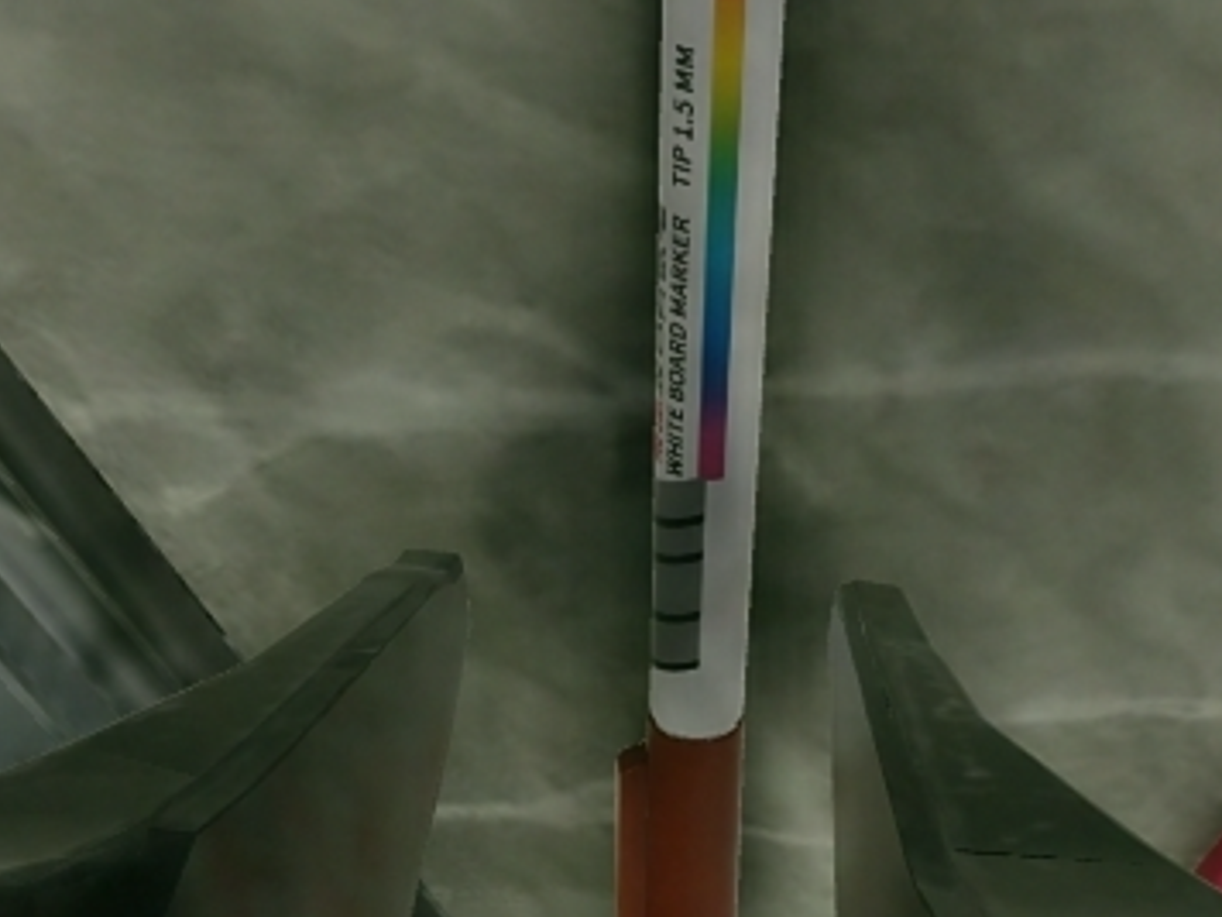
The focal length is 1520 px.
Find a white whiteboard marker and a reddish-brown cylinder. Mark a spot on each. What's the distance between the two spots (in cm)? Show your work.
White whiteboard marker: pixel (743, 18), depth ≈ 12.4 cm
Reddish-brown cylinder: pixel (684, 884), depth ≈ 17.4 cm
Gap across the image ≈ 8.7 cm
Depth gap = 17.4 - 12.4 = 5.0 cm
Distance = √(gap across the image² + depth gap²) = √(8.7² + 5.0²) = 10.0 cm
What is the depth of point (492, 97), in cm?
14.0
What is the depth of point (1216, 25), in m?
0.133
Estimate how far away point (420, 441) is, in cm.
15.9
